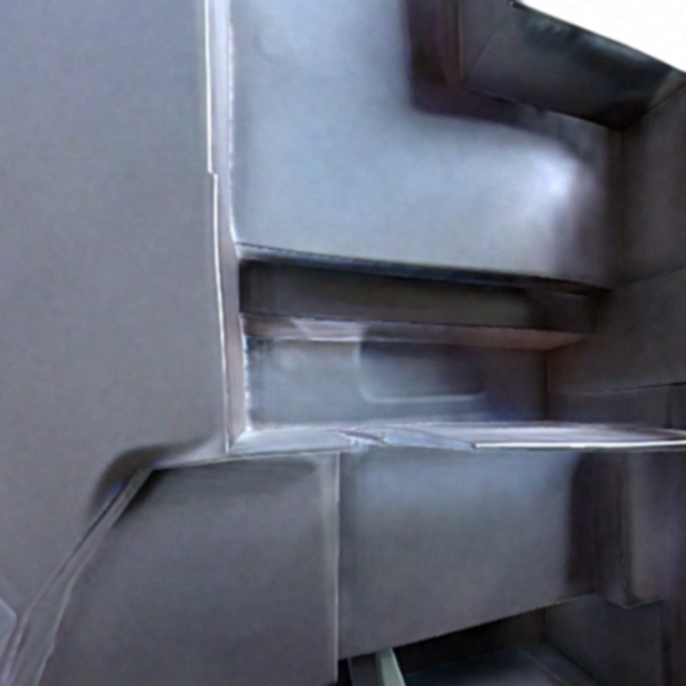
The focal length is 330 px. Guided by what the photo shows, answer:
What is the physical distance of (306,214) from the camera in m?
0.10

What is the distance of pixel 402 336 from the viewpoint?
0.426ft

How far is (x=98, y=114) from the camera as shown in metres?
0.07

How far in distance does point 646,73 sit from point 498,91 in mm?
45

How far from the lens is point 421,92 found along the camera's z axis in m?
0.12

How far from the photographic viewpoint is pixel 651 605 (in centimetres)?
9.7

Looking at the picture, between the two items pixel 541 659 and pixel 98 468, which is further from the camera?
pixel 541 659

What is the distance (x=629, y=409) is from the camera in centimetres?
12.1

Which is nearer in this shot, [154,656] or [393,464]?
[154,656]

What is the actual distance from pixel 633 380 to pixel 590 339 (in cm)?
2.3

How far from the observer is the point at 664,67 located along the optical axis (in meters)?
0.13

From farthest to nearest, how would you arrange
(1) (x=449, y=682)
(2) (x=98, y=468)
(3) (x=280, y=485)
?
(1) (x=449, y=682)
(3) (x=280, y=485)
(2) (x=98, y=468)

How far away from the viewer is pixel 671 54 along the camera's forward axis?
12.8cm

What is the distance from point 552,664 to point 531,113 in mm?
209

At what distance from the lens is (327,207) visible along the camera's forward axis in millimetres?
106

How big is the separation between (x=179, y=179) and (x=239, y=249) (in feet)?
0.10

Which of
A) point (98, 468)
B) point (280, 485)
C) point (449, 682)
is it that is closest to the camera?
point (98, 468)

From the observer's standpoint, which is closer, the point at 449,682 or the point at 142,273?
the point at 142,273

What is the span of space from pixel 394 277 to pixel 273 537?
8.7 cm

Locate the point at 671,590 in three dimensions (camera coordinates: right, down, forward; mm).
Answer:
(109, 85, 96)

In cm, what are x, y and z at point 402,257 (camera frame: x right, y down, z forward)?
(1.7, -2.2, 11.1)

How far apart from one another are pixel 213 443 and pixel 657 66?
17.0 cm

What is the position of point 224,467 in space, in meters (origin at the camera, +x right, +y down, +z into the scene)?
(-0.027, 0.029, 0.068)
